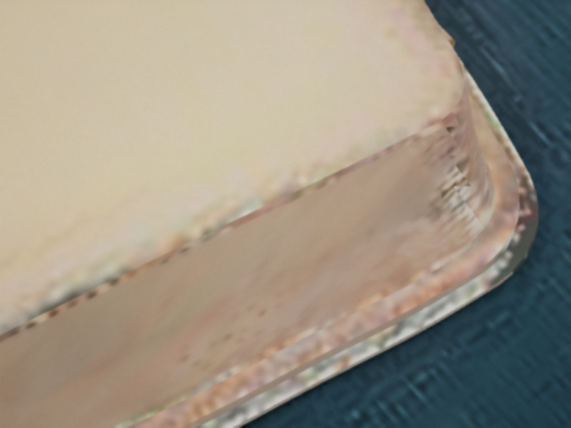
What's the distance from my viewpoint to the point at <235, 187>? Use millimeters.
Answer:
508 millimeters
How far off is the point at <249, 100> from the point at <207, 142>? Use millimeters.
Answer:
12 millimeters
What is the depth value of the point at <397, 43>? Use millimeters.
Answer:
521 millimeters
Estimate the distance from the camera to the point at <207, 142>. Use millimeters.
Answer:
511 millimeters
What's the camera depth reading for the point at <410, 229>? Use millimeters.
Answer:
539 millimeters
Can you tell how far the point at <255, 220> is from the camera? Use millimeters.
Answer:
509 millimeters
